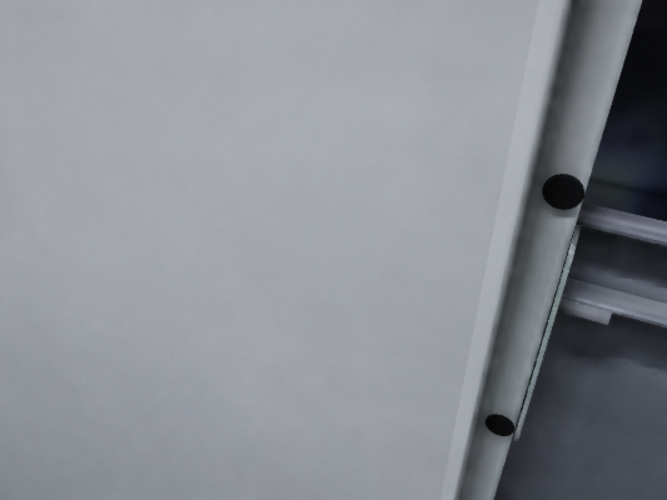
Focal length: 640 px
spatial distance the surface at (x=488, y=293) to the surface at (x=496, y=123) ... 3.1 inches
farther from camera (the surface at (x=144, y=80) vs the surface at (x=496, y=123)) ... The surface at (x=144, y=80)
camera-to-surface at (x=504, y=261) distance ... 10.0 inches
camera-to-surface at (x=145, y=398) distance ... 18.2 inches
